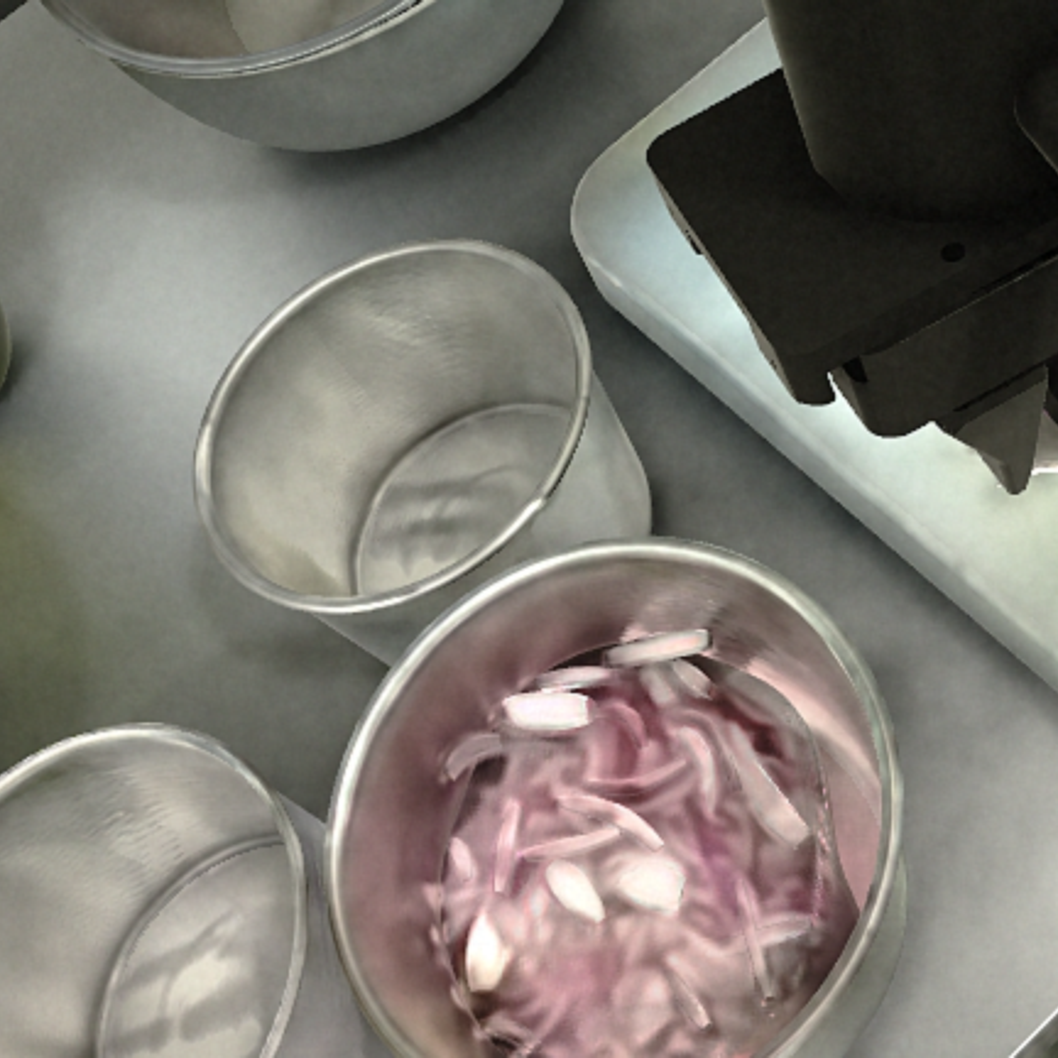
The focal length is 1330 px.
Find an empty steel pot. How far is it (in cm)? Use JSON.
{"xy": [478, 466], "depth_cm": 47.2}
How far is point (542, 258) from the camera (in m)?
0.512
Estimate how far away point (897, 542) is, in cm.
40.5
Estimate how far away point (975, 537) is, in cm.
38.0
